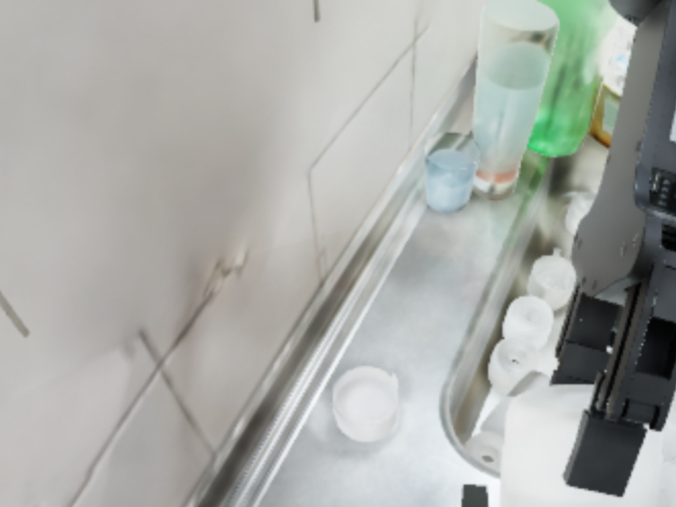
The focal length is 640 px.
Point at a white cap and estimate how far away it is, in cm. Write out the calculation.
Pixel: (378, 397)
Opposite edges: (364, 365), (364, 441)
Size in pixels = 441 − 365 = 76 px
True size ≈ 6.2 cm
Depth = focal length × true size ÷ size in pixels = 640 × 6.2 ÷ 76 = 52.2 cm
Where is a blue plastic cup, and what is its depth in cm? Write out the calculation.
Pixel: (462, 158)
Opposite edges: (451, 132), (451, 212)
Size in pixels = 212 − 132 = 80 px
True size ≈ 8.4 cm
Depth = focal length × true size ÷ size in pixels = 640 × 8.4 ÷ 80 = 67.2 cm
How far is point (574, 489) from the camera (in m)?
0.174
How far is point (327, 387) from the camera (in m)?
0.553
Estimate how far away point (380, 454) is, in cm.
51.7
